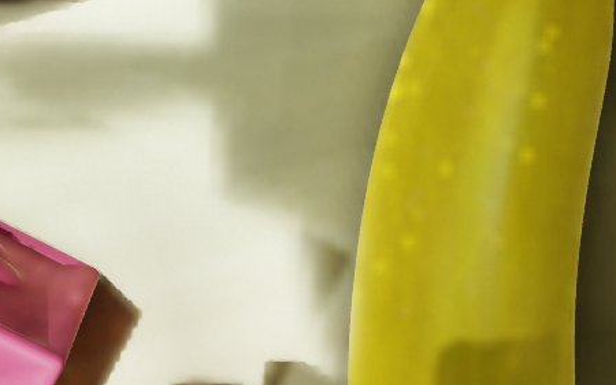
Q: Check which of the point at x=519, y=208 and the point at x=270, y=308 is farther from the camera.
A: the point at x=270, y=308
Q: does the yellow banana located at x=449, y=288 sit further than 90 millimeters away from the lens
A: yep
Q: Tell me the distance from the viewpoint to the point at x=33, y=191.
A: 223 millimeters
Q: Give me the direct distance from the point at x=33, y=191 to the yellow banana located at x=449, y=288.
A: 77 millimeters
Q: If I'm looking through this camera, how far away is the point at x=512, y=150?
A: 196 millimeters
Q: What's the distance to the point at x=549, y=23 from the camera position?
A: 196 millimeters
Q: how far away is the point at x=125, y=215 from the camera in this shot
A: 225 millimeters
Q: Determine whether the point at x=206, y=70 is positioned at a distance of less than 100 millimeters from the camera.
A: nope
